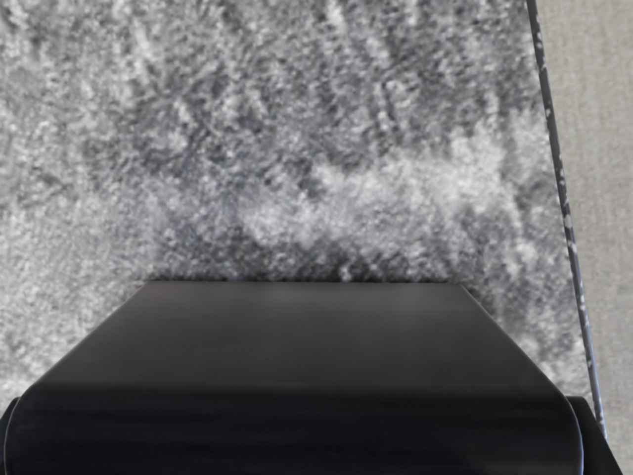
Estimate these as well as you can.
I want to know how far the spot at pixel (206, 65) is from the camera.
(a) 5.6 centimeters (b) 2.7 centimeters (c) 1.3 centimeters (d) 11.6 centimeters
d
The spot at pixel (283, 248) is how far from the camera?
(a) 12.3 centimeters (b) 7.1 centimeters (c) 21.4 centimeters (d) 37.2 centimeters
a
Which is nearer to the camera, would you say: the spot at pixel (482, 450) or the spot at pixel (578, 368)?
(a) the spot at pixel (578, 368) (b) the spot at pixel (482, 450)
b
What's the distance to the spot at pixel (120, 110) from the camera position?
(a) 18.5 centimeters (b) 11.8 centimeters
b
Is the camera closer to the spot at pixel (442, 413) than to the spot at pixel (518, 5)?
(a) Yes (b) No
a
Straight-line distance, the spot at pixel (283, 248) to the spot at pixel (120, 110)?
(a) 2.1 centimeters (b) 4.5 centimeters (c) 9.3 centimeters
b
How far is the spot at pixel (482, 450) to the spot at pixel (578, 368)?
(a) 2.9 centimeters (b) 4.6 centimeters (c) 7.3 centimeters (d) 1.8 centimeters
c
